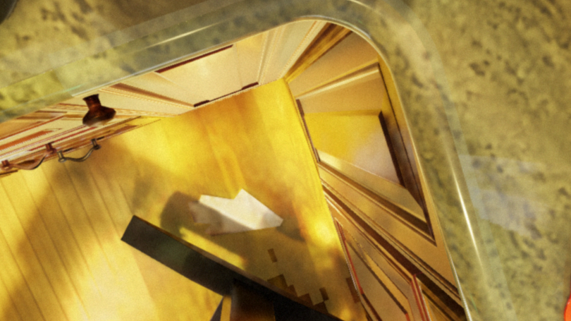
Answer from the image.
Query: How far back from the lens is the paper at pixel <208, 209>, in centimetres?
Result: 117.2cm.
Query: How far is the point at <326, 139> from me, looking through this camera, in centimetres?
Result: 75.9cm.
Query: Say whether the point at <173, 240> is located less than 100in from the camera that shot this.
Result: Yes.
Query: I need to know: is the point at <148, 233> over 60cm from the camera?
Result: Yes.
